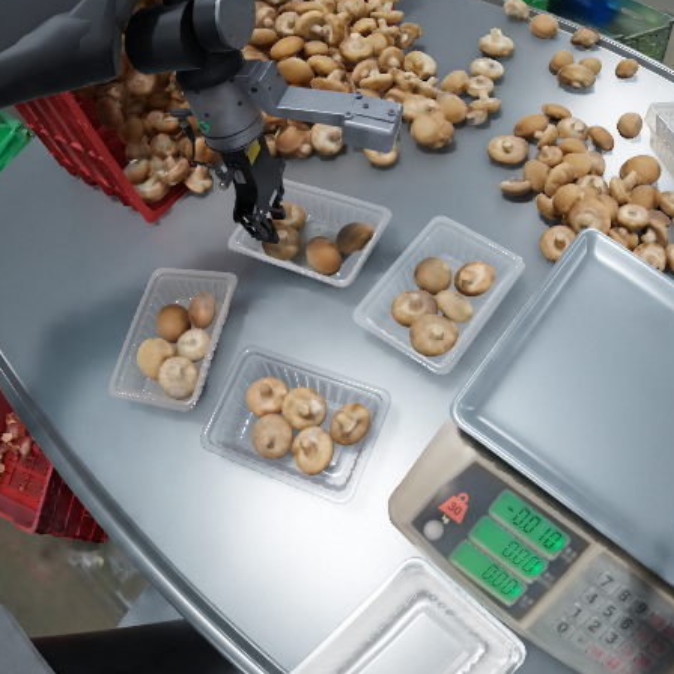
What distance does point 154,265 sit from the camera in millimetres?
653

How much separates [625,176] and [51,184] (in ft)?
3.02

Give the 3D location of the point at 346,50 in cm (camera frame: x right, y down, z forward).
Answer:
(0.6, -41.5, 65.2)

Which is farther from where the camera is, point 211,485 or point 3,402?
point 3,402

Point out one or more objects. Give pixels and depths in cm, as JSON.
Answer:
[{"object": "red crate", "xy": [51, 515], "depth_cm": 104.2}, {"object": "scale weighing pan", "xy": [613, 390], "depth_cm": 37.8}]

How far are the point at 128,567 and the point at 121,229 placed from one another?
979 mm

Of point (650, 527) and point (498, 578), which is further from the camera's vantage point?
point (498, 578)

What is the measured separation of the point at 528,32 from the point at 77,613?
5.895 ft

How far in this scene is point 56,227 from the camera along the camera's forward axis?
73.5cm

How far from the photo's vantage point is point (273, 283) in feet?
1.98

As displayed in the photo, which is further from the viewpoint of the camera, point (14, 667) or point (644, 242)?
point (644, 242)

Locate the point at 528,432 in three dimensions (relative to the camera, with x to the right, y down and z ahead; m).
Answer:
(0.153, 0.074, 0.376)

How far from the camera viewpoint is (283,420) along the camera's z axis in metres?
0.50

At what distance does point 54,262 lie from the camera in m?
0.70

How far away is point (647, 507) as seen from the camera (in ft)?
1.09

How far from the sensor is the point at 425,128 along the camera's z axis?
24.94 inches

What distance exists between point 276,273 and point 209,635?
1.357 ft

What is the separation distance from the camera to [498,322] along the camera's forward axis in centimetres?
53.6
